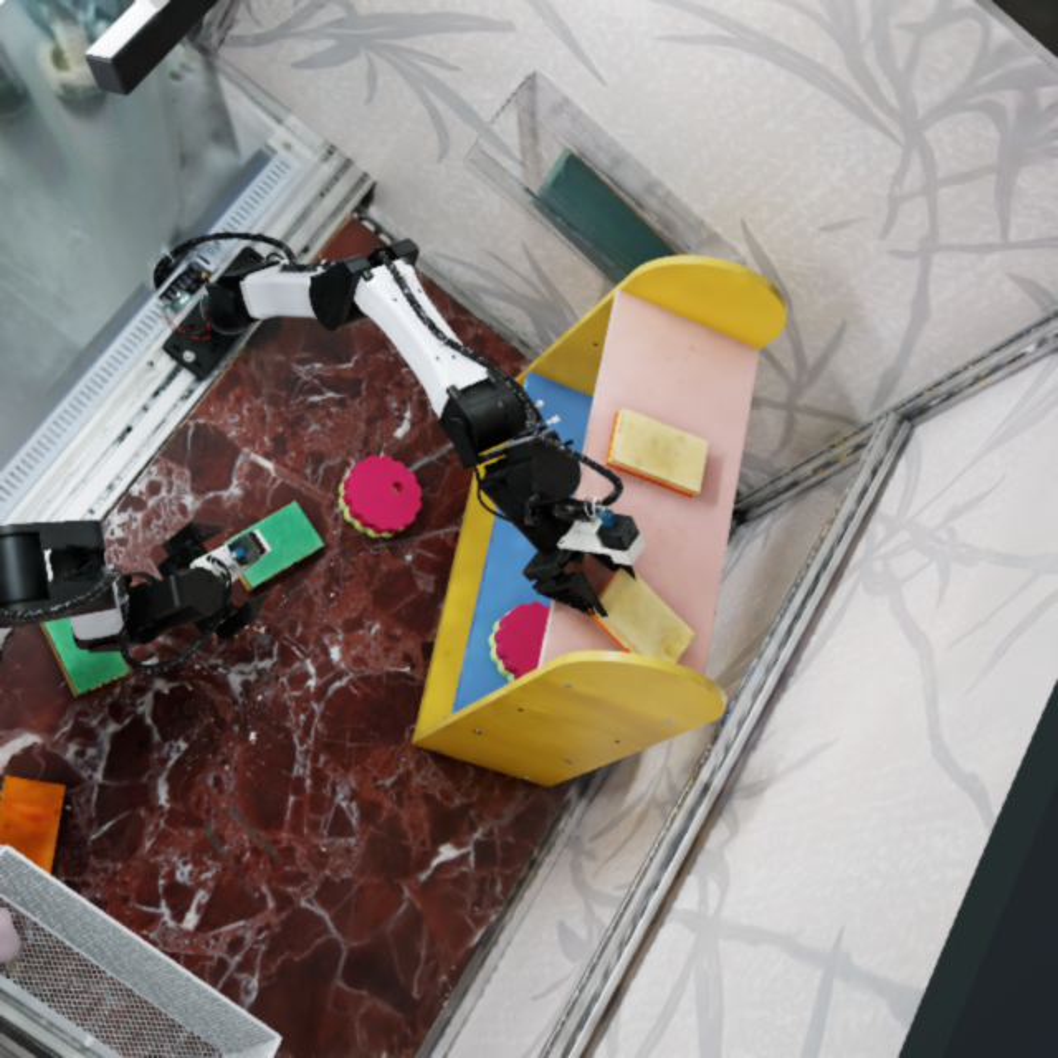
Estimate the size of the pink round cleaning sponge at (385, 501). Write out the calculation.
True size ≈ 10.4 cm
Opposite edges: (352, 468), (408, 524)
Size in the image = √((408 - 352)² + (524 - 468)²) = 79 px
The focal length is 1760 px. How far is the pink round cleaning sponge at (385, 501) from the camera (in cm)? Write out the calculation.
Depth = focal length × true size / size in the image = 1760 × 10.4 / 79 = 231.7 cm
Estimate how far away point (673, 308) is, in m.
2.143
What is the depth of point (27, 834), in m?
2.033
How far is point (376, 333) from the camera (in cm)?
244.6
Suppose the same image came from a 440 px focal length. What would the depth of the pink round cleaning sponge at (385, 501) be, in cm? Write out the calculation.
Depth = focal length × true size / size in the image = 440 × 10.4 / 79 = 57.9 cm
